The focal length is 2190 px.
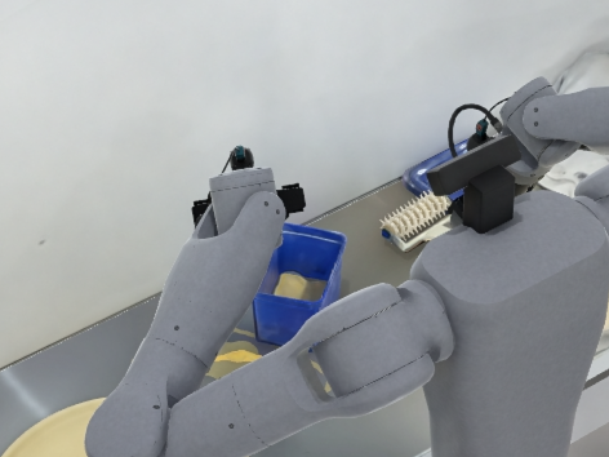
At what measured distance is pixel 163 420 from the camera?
241.9 cm

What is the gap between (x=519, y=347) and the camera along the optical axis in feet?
7.960

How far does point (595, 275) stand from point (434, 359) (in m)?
0.205

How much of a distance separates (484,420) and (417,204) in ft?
2.254

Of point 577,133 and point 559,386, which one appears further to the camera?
point 577,133

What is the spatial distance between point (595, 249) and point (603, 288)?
0.058 m

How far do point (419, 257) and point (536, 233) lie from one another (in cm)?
13.4

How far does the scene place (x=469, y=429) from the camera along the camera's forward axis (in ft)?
8.223

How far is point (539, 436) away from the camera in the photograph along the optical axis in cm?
256.9

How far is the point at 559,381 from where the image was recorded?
252.0 centimetres

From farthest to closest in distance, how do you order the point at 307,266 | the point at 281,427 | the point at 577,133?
the point at 307,266, the point at 577,133, the point at 281,427

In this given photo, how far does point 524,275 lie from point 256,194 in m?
0.341

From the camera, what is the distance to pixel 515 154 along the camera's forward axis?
2.441 m

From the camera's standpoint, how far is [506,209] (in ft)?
8.004

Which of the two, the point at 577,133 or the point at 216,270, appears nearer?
the point at 216,270

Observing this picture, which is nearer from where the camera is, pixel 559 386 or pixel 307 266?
pixel 559 386

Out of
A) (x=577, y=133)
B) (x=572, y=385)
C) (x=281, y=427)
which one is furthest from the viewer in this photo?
(x=577, y=133)

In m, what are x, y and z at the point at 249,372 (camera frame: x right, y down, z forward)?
(-0.060, 0.157, 2.397)

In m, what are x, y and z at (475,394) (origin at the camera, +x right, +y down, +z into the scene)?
(0.191, 0.186, 2.446)

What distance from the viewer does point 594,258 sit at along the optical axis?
95.57 inches

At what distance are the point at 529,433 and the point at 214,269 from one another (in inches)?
16.37

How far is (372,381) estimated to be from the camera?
2.341 m

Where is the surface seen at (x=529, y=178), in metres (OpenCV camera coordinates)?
(0.294, -0.065, 2.852)
